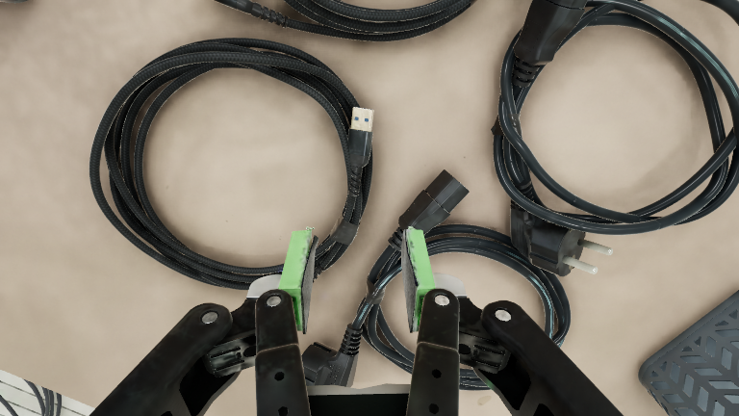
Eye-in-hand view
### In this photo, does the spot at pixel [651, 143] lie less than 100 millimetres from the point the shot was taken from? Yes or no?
no

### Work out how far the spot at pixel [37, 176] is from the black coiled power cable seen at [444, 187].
about 266 millimetres

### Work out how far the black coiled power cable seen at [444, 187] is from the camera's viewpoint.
about 218 millimetres

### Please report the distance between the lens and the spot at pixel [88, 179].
about 230 millimetres

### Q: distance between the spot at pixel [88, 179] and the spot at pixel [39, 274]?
about 88 millimetres

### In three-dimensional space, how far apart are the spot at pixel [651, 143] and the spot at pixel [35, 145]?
about 407 millimetres

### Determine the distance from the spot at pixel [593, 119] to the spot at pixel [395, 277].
about 173 millimetres

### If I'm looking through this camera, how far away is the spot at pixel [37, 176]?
about 228 millimetres

